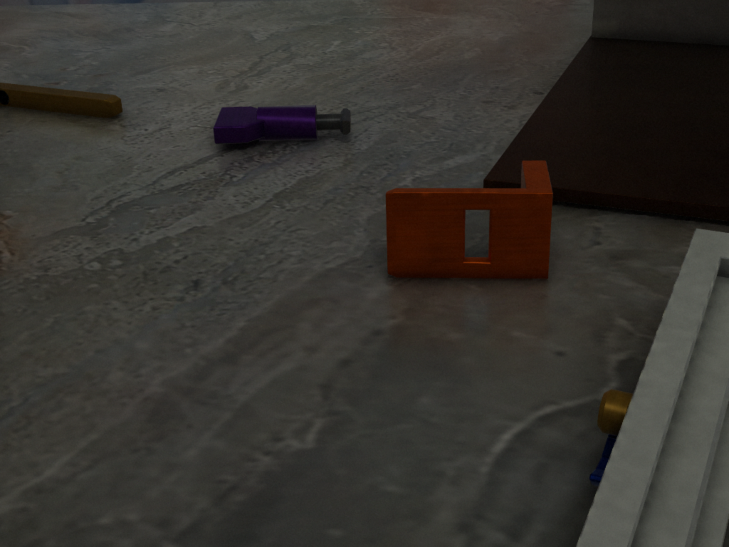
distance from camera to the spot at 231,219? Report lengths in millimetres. 380 mm
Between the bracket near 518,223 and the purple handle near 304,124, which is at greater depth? The purple handle
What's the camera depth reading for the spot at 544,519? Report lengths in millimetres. 227 mm
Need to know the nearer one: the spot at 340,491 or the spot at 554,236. The spot at 340,491
